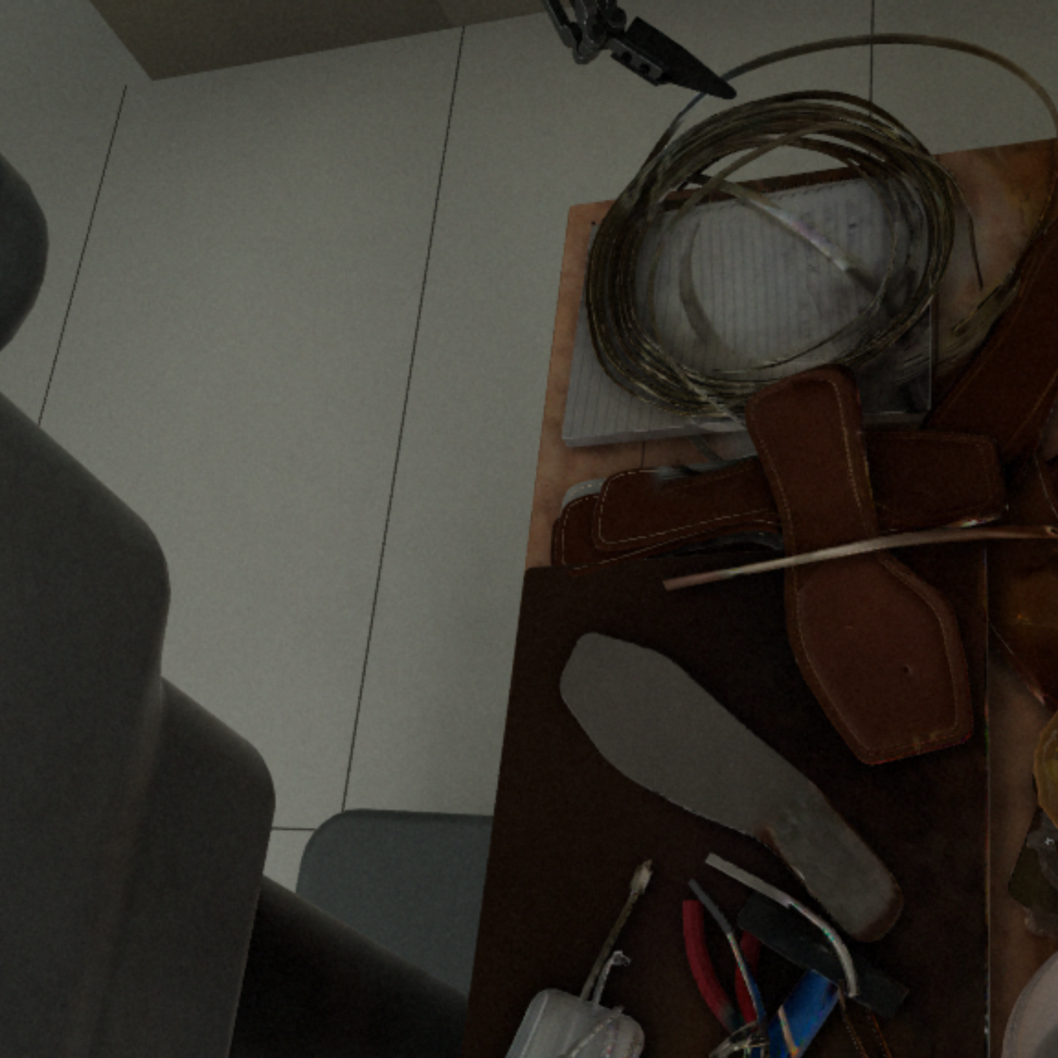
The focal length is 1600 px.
The breadth of the grey faced sandal sole seen at 741,796 is about 5.4 cm.
The brown insole seen at 878,687 lies at roughly 87.8 cm from the camera.
The maximum extent of the grey faced sandal sole seen at 741,796 is roughly 23.7 cm.
